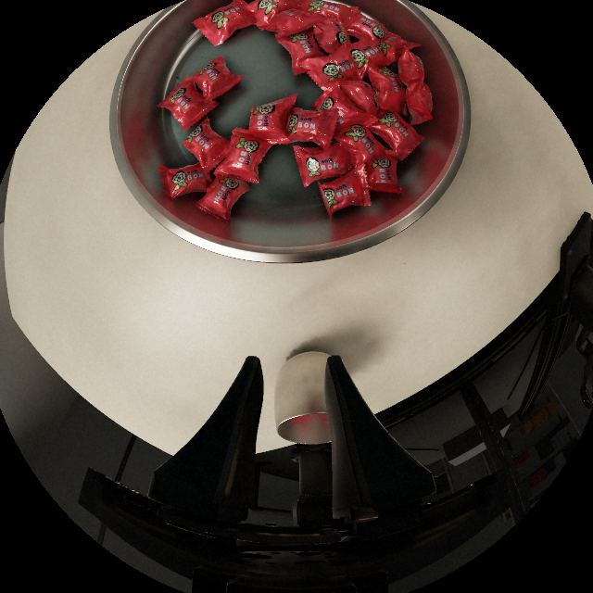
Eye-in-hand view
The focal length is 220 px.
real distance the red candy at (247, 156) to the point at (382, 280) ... 13.6 centimeters.
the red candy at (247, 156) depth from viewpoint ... 10.8 centimeters.
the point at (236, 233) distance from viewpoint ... 12.7 centimeters.
